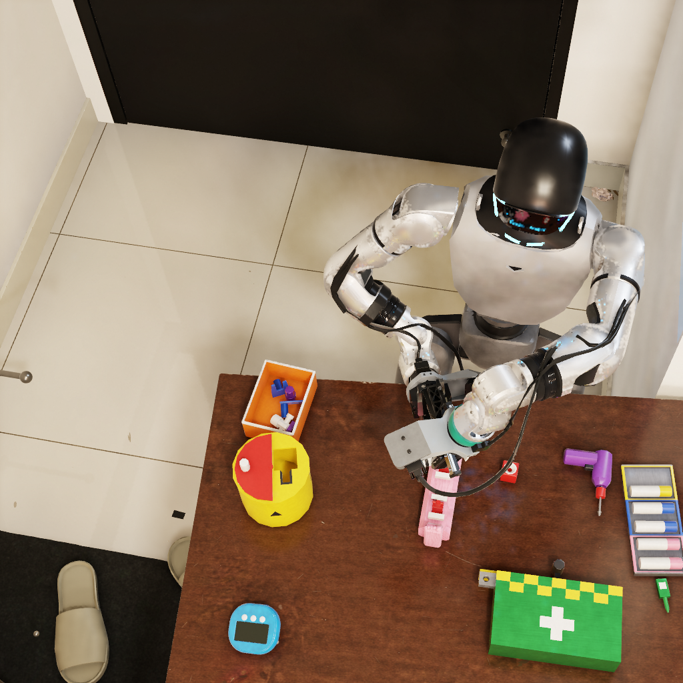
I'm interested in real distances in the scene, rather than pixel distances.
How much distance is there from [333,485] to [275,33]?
1424 millimetres

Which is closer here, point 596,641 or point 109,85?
point 596,641

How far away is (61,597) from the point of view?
235.5 cm

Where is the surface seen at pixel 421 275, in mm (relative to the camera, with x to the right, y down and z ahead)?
(211, -174, 2783)

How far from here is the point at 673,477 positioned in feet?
5.436

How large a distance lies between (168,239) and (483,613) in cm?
162.6

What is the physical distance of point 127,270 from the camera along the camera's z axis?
2837 mm

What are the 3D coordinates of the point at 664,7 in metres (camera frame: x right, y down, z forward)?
(0.720, -0.744, 2.365)

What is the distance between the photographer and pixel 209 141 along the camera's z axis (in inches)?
120.50

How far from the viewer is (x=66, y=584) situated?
237.2 cm

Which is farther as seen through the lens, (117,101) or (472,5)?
(117,101)

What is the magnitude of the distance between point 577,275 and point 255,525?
62.5 centimetres

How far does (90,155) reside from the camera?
3055mm

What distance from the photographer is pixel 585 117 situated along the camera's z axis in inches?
106.41

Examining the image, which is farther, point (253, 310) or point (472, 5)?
point (253, 310)

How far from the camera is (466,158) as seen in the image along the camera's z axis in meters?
2.934

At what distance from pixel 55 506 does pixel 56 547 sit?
106mm
